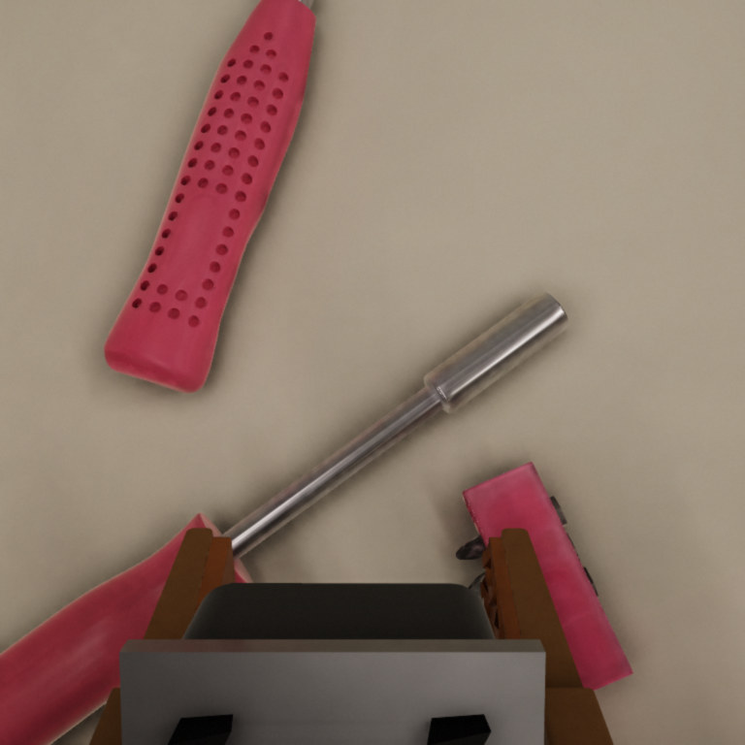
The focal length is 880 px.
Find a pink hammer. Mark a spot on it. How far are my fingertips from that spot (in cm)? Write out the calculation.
Where the fingertips would meet: pixel (357, 562), depth ≈ 14.7 cm
Pink hammer: pixel (198, 231), depth ≈ 20.2 cm
Forward = object depth − fingertip depth = 20.2 − 14.7 = 5.5 cm
Right of the fingertips ≈ -3.7 cm
Down from the fingertips ≈ -6.4 cm
Straight-line distance = √(forward² + right² + down²) = √(5.5² + (-3.7)² + (-6.4)²) = 9.2 cm
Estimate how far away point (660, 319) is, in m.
0.20
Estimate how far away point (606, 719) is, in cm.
17.9
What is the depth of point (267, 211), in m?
0.22
